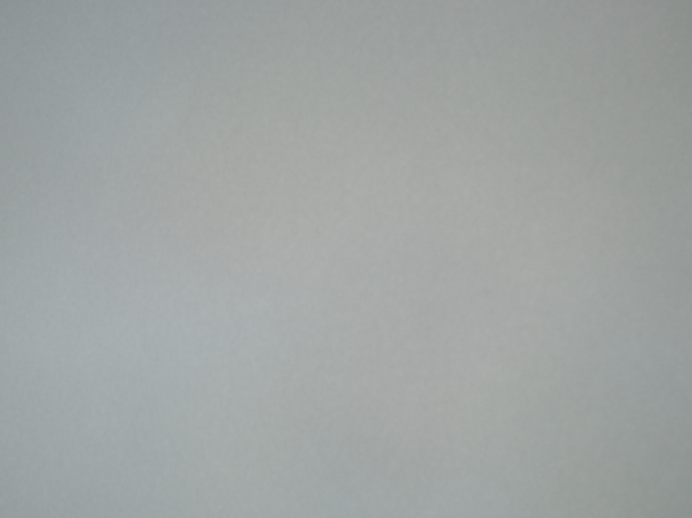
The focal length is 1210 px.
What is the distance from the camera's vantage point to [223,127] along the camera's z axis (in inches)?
11.00

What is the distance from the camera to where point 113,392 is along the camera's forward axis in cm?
29.6

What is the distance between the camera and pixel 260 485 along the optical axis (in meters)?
0.253

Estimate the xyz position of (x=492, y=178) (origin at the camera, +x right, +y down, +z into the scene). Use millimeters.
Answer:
(27, -15, 221)

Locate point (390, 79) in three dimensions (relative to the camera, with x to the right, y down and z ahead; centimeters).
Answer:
(0.9, -3.6, 24.3)

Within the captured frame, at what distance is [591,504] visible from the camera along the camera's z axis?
0.644 feet

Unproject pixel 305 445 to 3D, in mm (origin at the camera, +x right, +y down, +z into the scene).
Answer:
(-8, 38, 245)

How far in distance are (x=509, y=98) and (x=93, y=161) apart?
13.6cm

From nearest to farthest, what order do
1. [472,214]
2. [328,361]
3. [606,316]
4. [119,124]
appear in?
[606,316] → [472,214] → [328,361] → [119,124]

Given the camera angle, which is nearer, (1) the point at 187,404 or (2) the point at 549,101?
(2) the point at 549,101

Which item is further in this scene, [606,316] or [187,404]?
[187,404]

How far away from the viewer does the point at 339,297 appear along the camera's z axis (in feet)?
0.802

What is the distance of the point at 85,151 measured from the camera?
0.320 m

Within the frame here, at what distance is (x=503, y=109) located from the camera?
0.221 metres

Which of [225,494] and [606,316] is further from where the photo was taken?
[225,494]

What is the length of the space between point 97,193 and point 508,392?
14.5 cm

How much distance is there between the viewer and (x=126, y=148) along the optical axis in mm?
307

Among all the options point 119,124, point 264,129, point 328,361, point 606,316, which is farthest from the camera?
point 119,124

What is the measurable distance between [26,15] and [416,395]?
19.3cm

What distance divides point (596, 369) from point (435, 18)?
79 millimetres

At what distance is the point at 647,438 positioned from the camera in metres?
0.191

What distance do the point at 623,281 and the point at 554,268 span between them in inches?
0.55

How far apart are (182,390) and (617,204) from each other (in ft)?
0.391
